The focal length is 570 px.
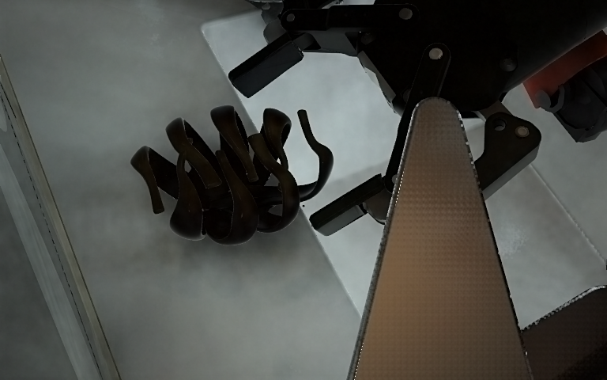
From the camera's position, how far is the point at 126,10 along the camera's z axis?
371 millimetres

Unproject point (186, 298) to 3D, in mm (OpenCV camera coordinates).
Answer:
(-59, 54, 286)

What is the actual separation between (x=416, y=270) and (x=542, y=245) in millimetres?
394

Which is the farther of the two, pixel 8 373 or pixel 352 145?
pixel 352 145

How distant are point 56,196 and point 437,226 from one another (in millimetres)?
226

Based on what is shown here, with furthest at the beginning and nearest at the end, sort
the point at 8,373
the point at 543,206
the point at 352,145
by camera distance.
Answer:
the point at 543,206
the point at 352,145
the point at 8,373

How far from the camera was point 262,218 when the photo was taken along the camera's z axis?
0.945ft

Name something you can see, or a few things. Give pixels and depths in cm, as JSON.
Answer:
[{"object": "faucet handle", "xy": [465, 302], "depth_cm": 13.8}]

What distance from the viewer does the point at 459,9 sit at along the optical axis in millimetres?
261

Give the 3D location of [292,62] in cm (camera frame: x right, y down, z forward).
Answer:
(-0.6, -6.7, 30.2)

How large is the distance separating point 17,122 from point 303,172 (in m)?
0.217

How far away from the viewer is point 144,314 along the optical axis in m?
0.279

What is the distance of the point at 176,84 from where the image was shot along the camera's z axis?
34.9 centimetres

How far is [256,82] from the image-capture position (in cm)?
30.0

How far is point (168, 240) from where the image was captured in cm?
29.9

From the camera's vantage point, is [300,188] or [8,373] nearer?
[8,373]

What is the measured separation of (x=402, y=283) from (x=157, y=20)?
29.4 centimetres

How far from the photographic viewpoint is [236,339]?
0.920ft
